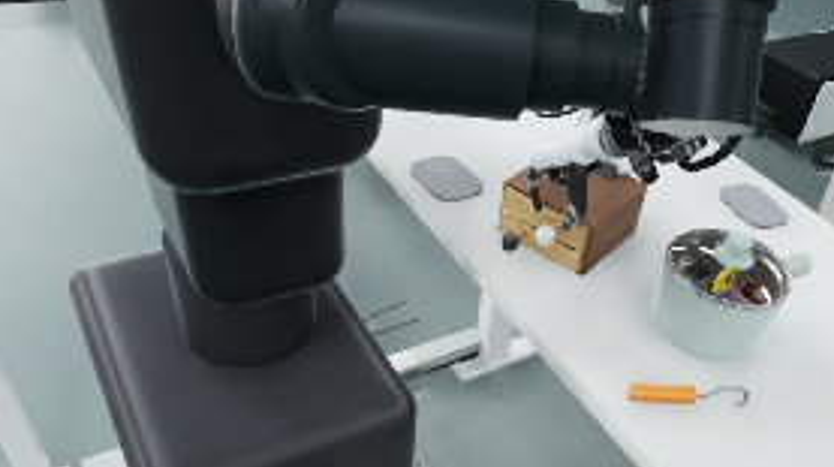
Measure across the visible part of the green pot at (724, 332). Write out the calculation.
True size ~ 14.3 cm
Opposite edges: (656, 289), (764, 336)
Size in the image = sqrt((764 - 656)**2 + (336 - 289)**2) = 118 px
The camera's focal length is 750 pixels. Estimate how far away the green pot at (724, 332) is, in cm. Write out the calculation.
Depth = focal length * true size / size in the image = 750 * 14.3 / 118 = 90.9 cm
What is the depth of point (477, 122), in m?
1.316
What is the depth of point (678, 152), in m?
0.735
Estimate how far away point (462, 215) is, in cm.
110.6
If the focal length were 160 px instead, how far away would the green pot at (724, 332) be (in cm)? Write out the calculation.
Depth = focal length * true size / size in the image = 160 * 14.3 / 118 = 19.4 cm
